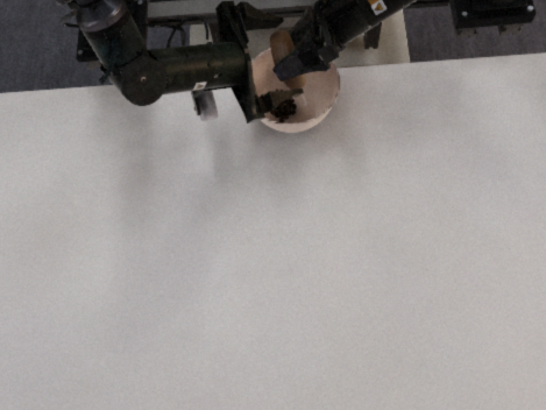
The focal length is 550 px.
(1) What's the camera's distance to the spot at pixel <111, 28>?
Solution: roughly 59.5 centimetres
(2) Estimate depth: the spot at pixel <57, 29>.
Solution: roughly 198.6 centimetres
(3) Given the spot at pixel <425, 25> and the spot at pixel <249, 324>, return the one closer to the camera.
Solution: the spot at pixel <249, 324>
(4) how far away is the spot at pixel <79, 153> from the spot at pixel <111, 28>
Solution: roughly 35.4 centimetres
(5) What's the depth to the spot at pixel <79, 153>?
Solution: roughly 90.1 centimetres
(6) the depth at the spot at pixel <61, 297>?
Solution: roughly 80.6 centimetres
(7) Can you tell how far the spot at pixel <500, 386> is from the camera?
Solution: roughly 72.3 centimetres
